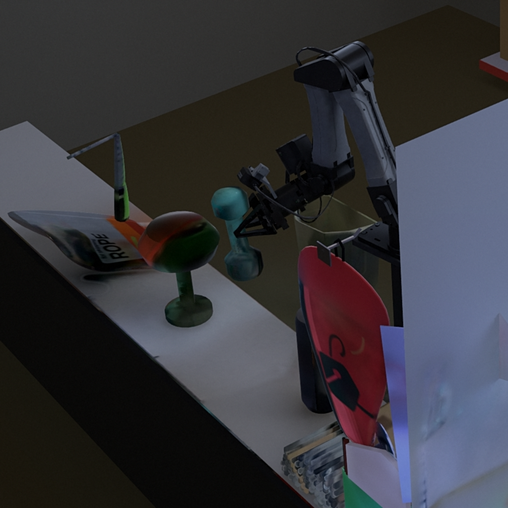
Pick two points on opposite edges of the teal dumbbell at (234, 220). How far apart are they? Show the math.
Actual size ≈ 19.4 cm
Endpoints: (226, 186), (248, 280)
Size in the image = sqrt((248 - 226)^2 + (280 - 186)^2) = 97 px
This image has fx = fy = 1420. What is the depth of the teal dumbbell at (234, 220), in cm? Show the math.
Depth = focal length * actual size / size in the image = 1420 * 19.4 / 97 = 284.0 cm
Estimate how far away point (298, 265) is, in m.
1.94
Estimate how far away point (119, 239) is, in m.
2.82
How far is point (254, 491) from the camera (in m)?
2.31
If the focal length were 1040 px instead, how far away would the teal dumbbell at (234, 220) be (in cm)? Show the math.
Depth = focal length * actual size / size in the image = 1040 * 19.4 / 97 = 208.0 cm
